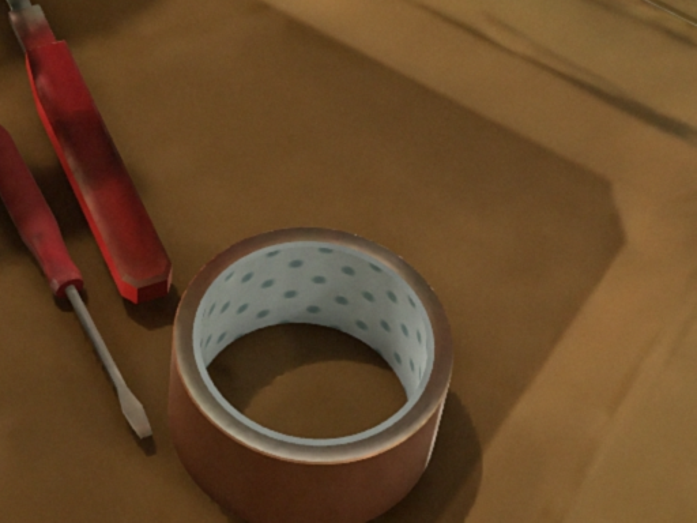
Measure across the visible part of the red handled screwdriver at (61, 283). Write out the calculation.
Physical size ≈ 1.3 cm
Edge pixels: (50, 289), (81, 274)
Apparent size = √((81 − 50)² + (289 − 274)²) = 34 px
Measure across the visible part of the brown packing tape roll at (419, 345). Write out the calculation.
Physical size ≈ 10.0 cm
Edge pixels: (170, 375), (451, 375)
Apparent size = 451 − 170 = 281 px
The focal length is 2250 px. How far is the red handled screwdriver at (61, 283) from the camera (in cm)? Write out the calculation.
Distance = focal length × physical size / apparent size = 2250 × 1.3 / 34 = 86.0 cm
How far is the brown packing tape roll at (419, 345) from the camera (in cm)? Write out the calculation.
Distance = focal length × physical size / apparent size = 2250 × 10.0 / 281 = 80.1 cm
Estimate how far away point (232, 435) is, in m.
0.78
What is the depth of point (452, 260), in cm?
89.3
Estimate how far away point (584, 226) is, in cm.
90.8
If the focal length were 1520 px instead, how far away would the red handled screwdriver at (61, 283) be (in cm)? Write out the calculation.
Distance = focal length × physical size / apparent size = 1520 × 1.3 / 34 = 58.1 cm
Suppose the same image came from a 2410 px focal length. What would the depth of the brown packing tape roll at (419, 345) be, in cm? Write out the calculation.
Distance = focal length × physical size / apparent size = 2410 × 10.0 / 281 = 85.8 cm
